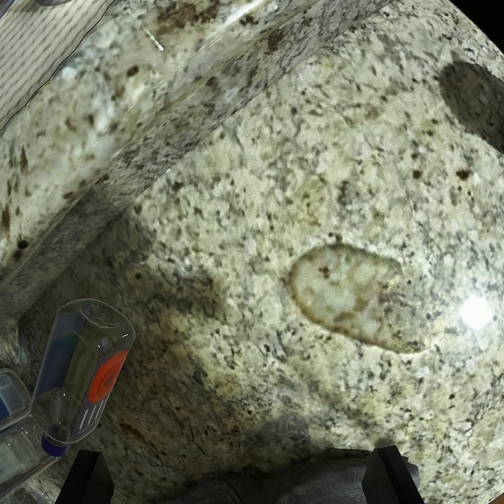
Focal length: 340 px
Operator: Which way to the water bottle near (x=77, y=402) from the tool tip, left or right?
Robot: Left
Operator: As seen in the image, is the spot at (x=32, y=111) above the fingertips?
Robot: Yes
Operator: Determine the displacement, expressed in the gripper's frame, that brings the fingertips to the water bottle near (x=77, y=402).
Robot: Left: 13.0 cm, down: 8.9 cm, forward: 12.0 cm
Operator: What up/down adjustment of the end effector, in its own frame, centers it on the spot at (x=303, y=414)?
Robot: Down: 10.3 cm
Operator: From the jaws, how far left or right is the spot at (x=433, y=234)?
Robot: Right: 15.5 cm
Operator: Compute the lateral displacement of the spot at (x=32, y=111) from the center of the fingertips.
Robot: Left: 12.9 cm
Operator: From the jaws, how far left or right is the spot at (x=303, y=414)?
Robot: Right: 5.8 cm
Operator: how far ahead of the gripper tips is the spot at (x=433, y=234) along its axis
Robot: Around 14.2 cm
